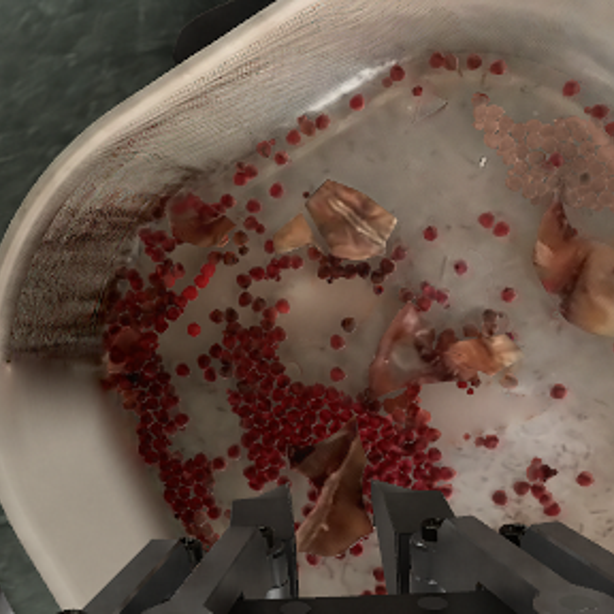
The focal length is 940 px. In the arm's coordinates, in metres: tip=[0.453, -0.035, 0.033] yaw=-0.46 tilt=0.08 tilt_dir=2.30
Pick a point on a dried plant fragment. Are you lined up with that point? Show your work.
Dried plant fragment: at (207, 233)
Where the gripper would land: (330, 435)
Gap right in the picture ≈ -0.034 m
Gap up in the picture ≈ 0.065 m
Picture right, in the arm's axes = (cos(yaw), sin(yaw)) = (cos(-0.46), sin(-0.46)) = (0.896, -0.444)
Picture up, in the arm's axes = (-sin(yaw), cos(yaw)) = (0.444, 0.896)
Move = gap right × picture right + gap up × picture up = -0.034 × (0.896, -0.444) + 0.065 × (0.444, 0.896) = (-0.002, 0.073) m
New position = tip + move = (0.453, -0.035) + (-0.002, 0.073) = (0.451, 0.038) m
Length of the move = √((-0.002)² + 0.073²) = 0.073 m
Lined up (within 0.02 m)? 0.073 ≥ 0.02, so no
